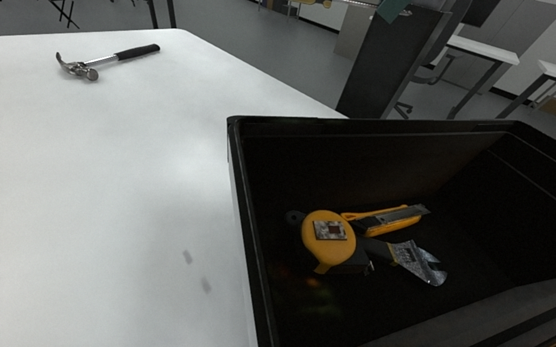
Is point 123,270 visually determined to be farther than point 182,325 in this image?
Yes

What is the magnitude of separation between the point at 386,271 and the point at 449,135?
174 millimetres

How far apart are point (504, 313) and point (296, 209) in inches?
7.54

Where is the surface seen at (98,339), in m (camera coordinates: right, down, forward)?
(-0.148, 0.136, 0.164)

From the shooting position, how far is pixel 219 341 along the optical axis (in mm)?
176

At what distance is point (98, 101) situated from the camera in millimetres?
376

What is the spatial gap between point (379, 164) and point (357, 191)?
52 mm

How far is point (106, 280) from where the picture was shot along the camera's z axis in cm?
19.2

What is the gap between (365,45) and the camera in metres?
0.514

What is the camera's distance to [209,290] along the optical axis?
20.0cm

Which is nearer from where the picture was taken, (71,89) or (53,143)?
(53,143)

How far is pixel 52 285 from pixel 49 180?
0.143m

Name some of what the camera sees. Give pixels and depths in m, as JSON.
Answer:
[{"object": "utility knife", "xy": [387, 222], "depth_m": 0.259}, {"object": "yellow tape measure", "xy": [316, 238], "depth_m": 0.201}, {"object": "hammer", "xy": [77, 71], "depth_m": 0.407}]

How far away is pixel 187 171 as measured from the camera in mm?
298

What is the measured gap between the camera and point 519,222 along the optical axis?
0.818 ft

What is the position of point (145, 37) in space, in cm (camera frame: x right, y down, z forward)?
(-42.3, -43.7, 64.0)

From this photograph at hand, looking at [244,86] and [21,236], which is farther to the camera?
[244,86]

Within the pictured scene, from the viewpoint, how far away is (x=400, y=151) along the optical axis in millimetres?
226
